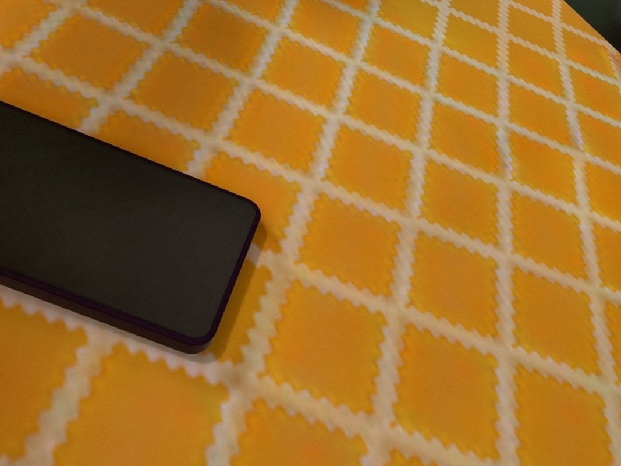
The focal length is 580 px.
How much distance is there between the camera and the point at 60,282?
214 mm

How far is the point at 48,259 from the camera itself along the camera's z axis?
0.218m

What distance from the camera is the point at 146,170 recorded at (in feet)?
0.849

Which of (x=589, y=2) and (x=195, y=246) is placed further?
(x=589, y=2)

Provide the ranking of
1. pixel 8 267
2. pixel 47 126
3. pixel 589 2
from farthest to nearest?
pixel 589 2
pixel 47 126
pixel 8 267

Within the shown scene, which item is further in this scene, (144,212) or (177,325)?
(144,212)

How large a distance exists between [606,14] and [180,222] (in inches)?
18.47

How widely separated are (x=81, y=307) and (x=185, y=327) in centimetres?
3.9

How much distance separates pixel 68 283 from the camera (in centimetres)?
21.5

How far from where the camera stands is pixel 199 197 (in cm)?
25.9

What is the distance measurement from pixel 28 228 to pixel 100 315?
0.046 metres

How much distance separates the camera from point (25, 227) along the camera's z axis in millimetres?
223

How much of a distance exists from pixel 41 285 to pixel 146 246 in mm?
43

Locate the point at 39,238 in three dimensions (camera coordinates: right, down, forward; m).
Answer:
(-0.105, 0.002, 0.222)

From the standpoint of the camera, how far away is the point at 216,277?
237mm

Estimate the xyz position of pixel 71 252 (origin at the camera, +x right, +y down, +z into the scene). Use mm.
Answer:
(-93, 8, 223)

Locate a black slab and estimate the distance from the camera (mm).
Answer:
(54, 208), 232 mm

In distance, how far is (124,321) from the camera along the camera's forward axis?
215 millimetres
